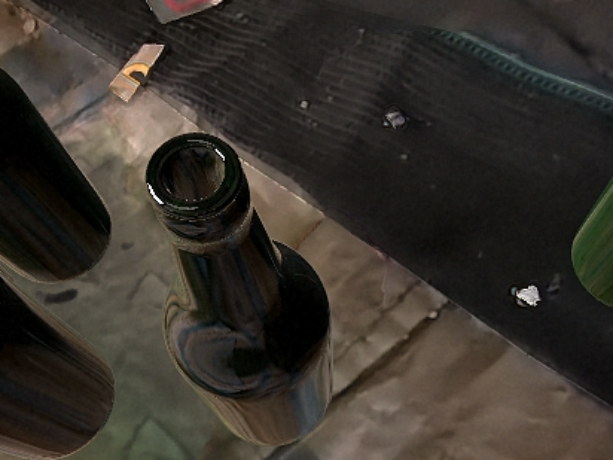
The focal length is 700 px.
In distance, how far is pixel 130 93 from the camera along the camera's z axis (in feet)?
1.690

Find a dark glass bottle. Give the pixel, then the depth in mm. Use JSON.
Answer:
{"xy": [243, 352], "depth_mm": 262}

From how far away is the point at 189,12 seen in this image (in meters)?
0.538

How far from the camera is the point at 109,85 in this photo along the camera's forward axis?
1.697ft

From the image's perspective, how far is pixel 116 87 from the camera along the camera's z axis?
0.517 m

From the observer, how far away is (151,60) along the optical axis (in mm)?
526

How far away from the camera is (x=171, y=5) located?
0.542m

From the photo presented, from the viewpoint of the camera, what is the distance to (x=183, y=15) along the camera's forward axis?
0.537 m

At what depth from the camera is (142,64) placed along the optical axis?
525mm
